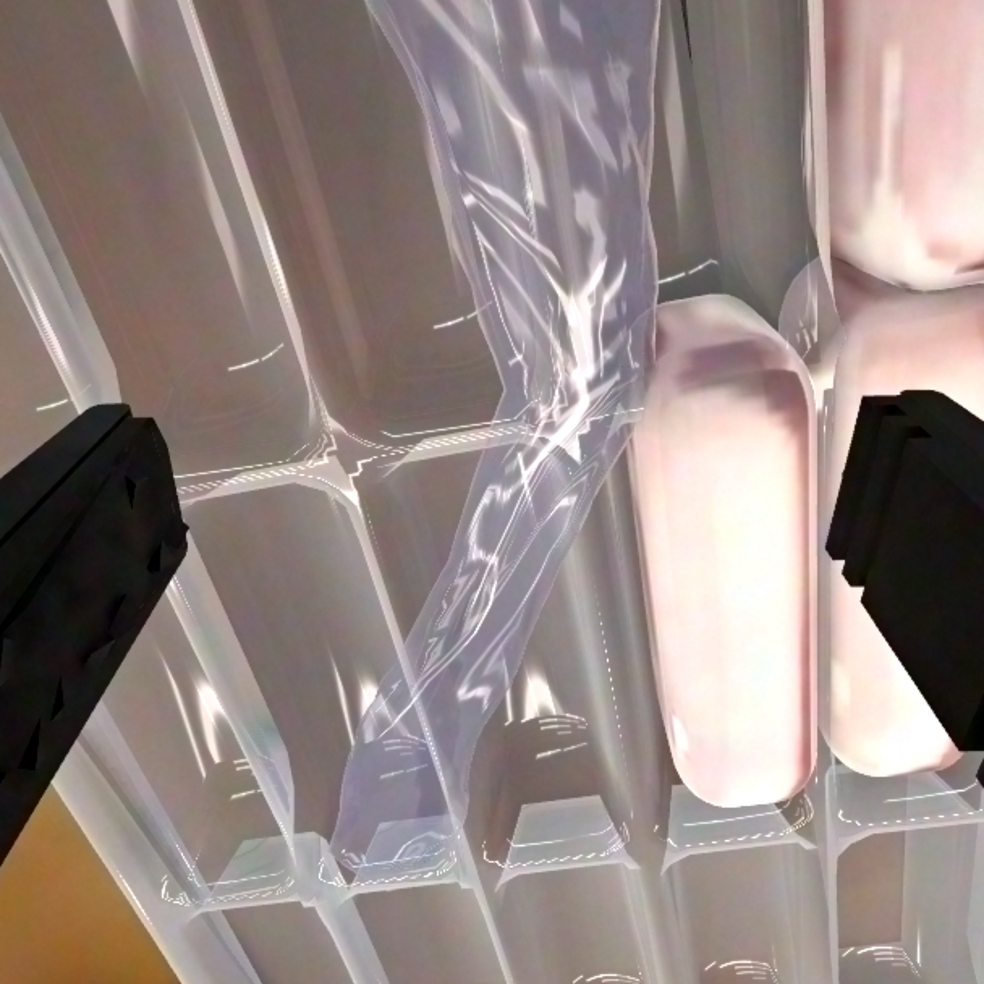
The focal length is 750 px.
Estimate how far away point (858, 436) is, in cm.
6.5
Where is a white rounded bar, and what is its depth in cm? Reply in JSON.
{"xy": [719, 601], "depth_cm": 13.7}
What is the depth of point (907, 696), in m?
0.145
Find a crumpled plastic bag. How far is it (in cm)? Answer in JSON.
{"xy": [526, 59], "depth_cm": 9.8}
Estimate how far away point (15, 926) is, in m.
0.242
